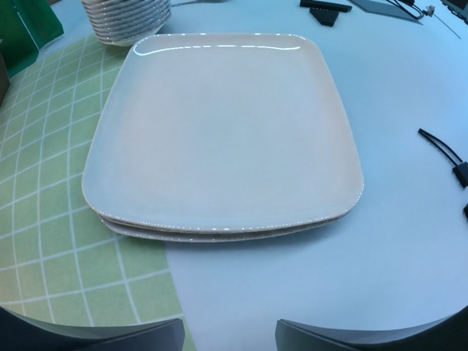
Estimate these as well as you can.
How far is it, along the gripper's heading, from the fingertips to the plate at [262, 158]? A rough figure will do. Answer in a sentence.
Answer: Measured along the approach axis, the fingertips are short of the plate at [262, 158] by 5 inches.
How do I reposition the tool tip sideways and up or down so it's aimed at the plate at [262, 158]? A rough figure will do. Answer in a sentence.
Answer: The planar move that aligns the end effector with the plate at [262, 158] is 1 inch right and 2 inches up.
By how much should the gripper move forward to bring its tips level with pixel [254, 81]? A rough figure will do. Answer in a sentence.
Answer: Moving straight along its axis, the tool tip reaches the level of pixel [254, 81] after 7 inches.
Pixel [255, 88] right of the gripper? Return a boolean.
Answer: True
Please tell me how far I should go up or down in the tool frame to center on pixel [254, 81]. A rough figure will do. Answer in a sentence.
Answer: In the end effector's frame, the vertical correction needed to align with pixel [254, 81] is 5 inches up.
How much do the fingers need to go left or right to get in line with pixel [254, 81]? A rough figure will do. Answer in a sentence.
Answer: For the fingers to line up with pixel [254, 81], the hand should shift 1 inch right.
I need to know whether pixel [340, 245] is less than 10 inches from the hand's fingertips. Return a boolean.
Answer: True
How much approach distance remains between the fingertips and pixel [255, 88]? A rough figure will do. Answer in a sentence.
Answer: The forward distance from the fingertips along the gripper's axis to pixel [255, 88] is 7 inches.
